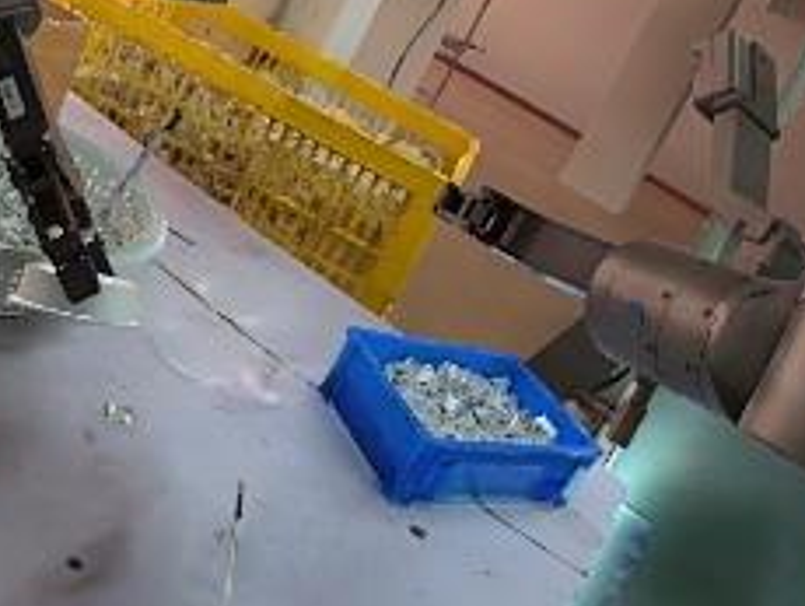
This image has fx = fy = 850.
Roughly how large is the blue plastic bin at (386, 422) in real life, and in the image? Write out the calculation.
True size ≈ 21.7 cm
Opposite edges: (336, 410), (597, 455)
Size in the image = √((597 - 336)² + (455 - 410)²) = 265 px
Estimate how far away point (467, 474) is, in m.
0.618
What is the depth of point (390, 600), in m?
0.490
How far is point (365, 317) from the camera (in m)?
0.876
